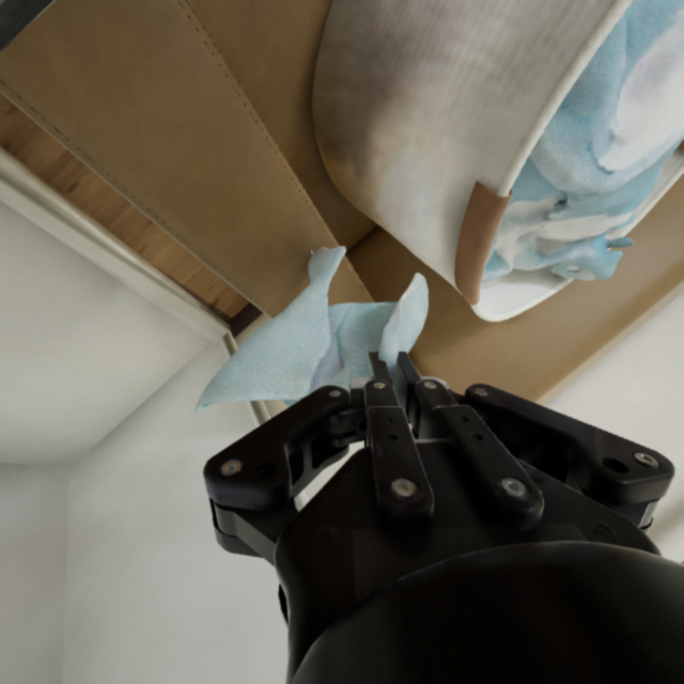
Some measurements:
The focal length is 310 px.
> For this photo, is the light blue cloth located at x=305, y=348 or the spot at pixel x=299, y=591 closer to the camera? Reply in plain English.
In this photo, of the light blue cloth located at x=305, y=348 and the spot at pixel x=299, y=591, the one closer to the camera is the spot at pixel x=299, y=591.
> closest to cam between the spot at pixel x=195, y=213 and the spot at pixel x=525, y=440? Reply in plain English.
Of the spot at pixel x=195, y=213 and the spot at pixel x=525, y=440, the one in front from the camera's view is the spot at pixel x=525, y=440.
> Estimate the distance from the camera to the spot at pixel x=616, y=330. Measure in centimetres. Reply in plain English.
The depth of the spot at pixel x=616, y=330 is 50 cm.
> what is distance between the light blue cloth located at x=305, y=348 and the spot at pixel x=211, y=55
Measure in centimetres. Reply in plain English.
The vector from the light blue cloth located at x=305, y=348 to the spot at pixel x=211, y=55 has a length of 17 cm.
